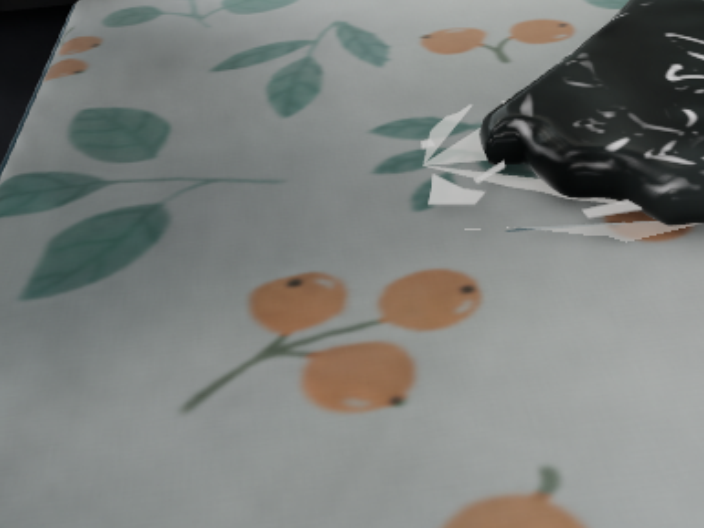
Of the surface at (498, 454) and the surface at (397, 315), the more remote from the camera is the surface at (397, 315).
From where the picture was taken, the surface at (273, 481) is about 7 inches away.
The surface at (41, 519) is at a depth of 7 inches.
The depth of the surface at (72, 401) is 8 inches.
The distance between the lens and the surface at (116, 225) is 11 inches.
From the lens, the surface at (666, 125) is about 10 inches away.
